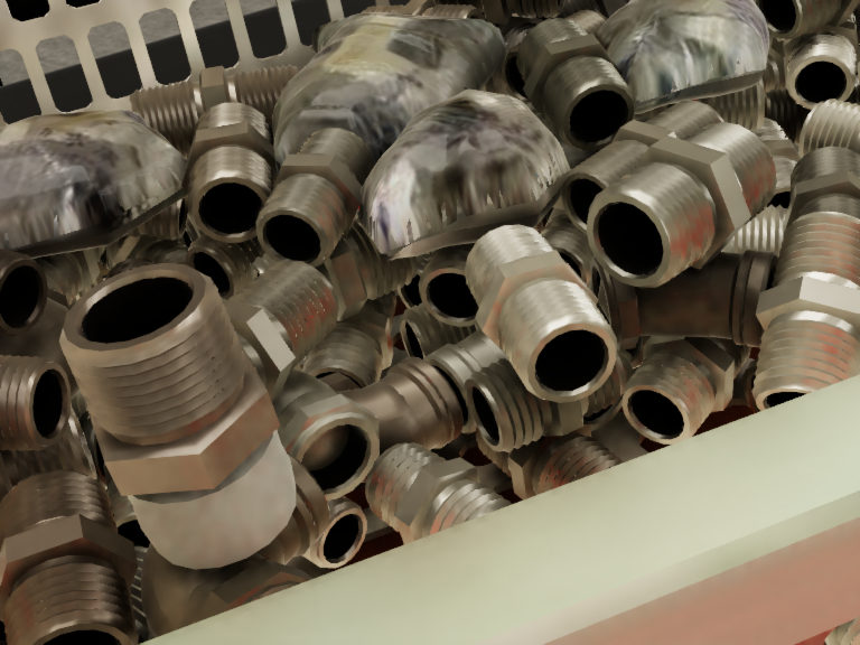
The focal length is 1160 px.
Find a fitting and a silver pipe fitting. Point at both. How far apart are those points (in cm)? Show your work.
Fitting: at (160, 320), depth ~ 18.8 cm
Silver pipe fitting: at (547, 321), depth ~ 21.3 cm
Gap in the image plane ~ 6.5 cm
Depth gap = 21.3 - 18.8 = 2.5 cm
Straight-line distance = sqrt(gap in the image plane**2 + depth gap**2) = sqrt(6.5**2 + 2.5**2) = 7.0 cm
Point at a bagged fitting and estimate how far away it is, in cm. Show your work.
Location: (476, 137)
Edges: (360, 193), (559, 143)
Size in pixels = sqrt((559 - 360)**2 + (193 - 143)**2) = 205 px
Real size ~ 4.7 cm
Distance = focal length * real size / size in pixels = 1160 * 4.7 / 205 = 26.6 cm
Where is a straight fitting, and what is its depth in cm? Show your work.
Location: (570, 67)
Edges: (538, 111), (609, 55)
Size in pixels = sqrt((609 - 538)**2 + (111 - 55)**2) = 90 px
Real size ~ 2.2 cm
Distance = focal length * real size / size in pixels = 1160 * 2.2 / 90 = 28.4 cm
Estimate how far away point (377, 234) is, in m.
0.258
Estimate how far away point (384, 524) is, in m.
0.263
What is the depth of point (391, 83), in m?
0.294
